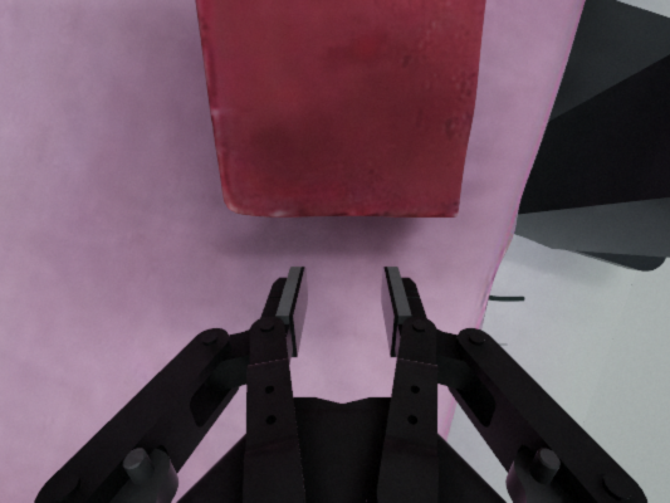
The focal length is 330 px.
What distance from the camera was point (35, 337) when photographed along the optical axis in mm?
226

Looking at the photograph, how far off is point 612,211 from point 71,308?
0.438 metres

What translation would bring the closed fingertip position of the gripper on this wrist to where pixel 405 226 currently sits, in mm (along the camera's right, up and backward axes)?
(41, 34, -57)

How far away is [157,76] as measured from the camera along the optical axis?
21.5cm

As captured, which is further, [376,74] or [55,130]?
[55,130]

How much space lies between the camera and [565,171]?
0.367m

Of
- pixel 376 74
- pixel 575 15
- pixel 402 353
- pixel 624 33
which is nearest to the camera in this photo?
pixel 402 353

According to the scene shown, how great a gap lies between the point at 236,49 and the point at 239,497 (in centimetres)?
15.3

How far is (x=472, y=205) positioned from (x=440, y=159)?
0.072m

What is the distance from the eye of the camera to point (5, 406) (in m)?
0.230

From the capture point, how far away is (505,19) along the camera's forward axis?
0.206 m

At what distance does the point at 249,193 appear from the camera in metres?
0.161

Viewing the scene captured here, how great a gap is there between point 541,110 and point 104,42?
278 millimetres

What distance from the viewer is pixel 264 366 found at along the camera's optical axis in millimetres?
98

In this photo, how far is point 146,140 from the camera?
217mm

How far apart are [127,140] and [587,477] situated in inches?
10.51

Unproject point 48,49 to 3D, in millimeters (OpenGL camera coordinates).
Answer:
(-179, 126, -216)

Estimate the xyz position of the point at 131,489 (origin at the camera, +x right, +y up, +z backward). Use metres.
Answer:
(-0.049, -0.057, -0.082)

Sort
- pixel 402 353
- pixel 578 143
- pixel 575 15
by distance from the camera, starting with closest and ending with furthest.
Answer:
1. pixel 402 353
2. pixel 575 15
3. pixel 578 143

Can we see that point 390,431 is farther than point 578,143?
No

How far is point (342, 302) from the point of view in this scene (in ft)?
0.717

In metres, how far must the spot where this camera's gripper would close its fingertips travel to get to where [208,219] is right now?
0.112

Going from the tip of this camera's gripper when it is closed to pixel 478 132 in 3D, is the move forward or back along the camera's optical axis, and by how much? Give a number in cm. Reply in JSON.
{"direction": "forward", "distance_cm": 5.2}

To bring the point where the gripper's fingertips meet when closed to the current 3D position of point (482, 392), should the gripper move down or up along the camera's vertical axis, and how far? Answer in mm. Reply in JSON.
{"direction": "down", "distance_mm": 32}

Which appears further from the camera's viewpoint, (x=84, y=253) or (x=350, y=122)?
(x=84, y=253)

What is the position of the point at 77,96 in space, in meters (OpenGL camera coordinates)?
(-0.162, 0.098, -0.217)
